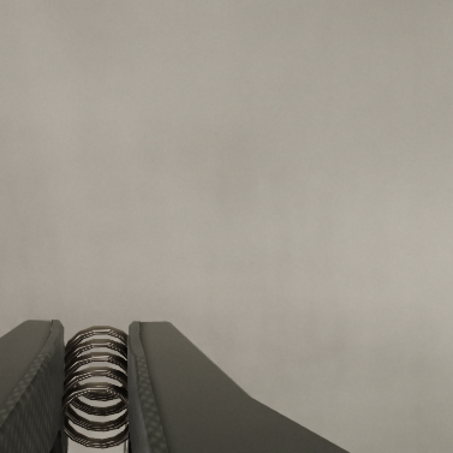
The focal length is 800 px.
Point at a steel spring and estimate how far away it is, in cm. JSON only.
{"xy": [77, 391], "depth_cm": 8.8}
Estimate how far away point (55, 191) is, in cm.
12.2
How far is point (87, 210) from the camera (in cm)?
12.3
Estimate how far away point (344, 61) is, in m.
0.114
